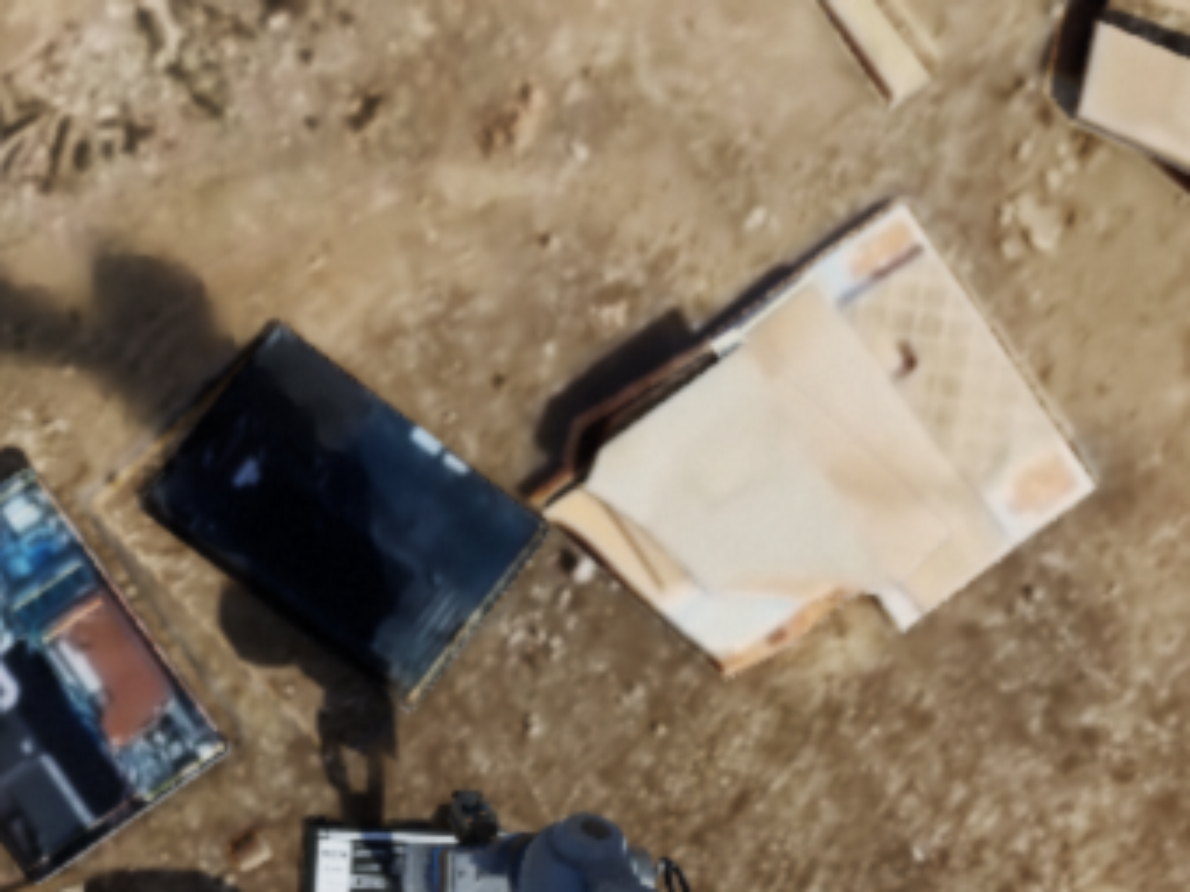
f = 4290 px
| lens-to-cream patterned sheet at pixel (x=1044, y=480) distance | 3.93 m |
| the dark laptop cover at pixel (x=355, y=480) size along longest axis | 0.31 m |
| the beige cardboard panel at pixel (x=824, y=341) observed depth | 3.92 m |
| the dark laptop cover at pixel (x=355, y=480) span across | 0.21 m |
